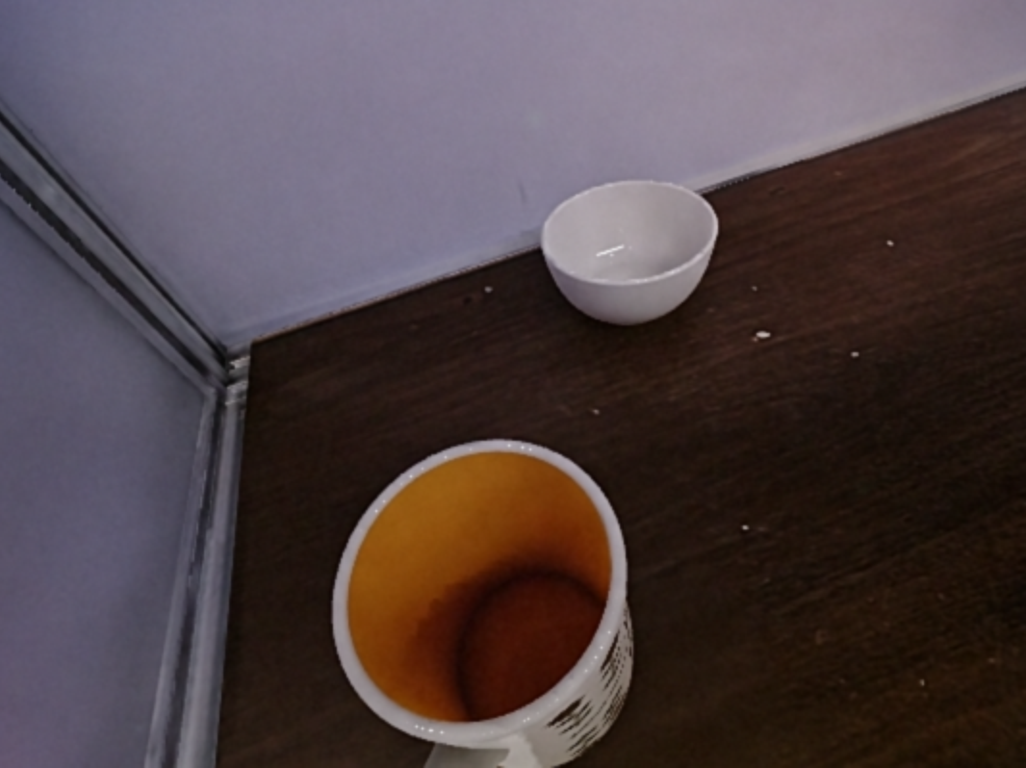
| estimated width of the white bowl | 10.6 cm. |
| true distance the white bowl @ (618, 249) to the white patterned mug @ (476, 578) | 26.9 cm. |
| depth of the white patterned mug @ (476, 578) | 24.9 cm. |
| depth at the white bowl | 40.7 cm. |
